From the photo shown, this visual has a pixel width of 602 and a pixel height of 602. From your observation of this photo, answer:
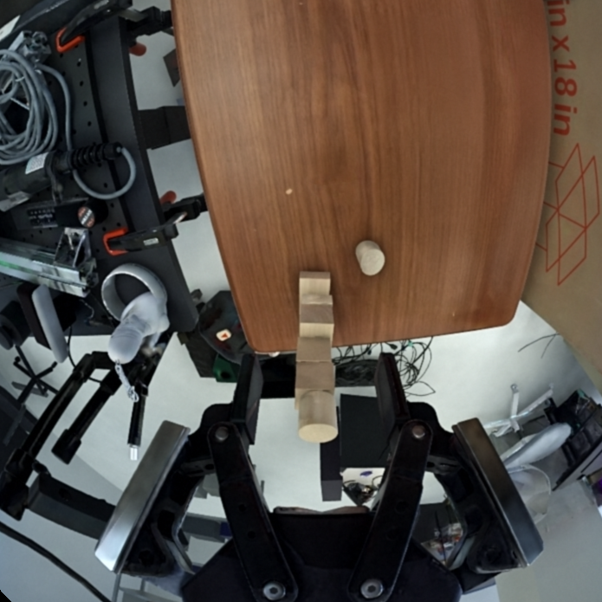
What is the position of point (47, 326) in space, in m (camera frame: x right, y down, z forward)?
(-0.345, 0.037, 0.301)

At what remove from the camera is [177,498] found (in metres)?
0.094

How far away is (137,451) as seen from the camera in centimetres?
30.2

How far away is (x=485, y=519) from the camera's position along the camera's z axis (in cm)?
6.6

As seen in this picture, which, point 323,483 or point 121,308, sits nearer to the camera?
point 121,308

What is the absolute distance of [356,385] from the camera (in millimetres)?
1489

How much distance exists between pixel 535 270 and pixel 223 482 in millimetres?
384

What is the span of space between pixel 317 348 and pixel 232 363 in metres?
1.200

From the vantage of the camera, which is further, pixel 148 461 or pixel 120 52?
pixel 120 52

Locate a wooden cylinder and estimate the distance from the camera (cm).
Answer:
(319, 404), 20.6 cm

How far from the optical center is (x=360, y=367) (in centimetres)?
139.9

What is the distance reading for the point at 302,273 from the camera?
289 mm

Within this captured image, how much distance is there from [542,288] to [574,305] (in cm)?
5.3

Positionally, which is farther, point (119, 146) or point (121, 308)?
point (121, 308)

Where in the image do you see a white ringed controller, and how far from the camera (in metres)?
(120, 346), 0.285 metres

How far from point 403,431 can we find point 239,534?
65mm

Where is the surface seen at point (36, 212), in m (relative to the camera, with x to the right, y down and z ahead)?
(-0.361, -0.115, 0.280)

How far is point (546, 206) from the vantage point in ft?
0.800

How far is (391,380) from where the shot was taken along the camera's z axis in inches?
4.56
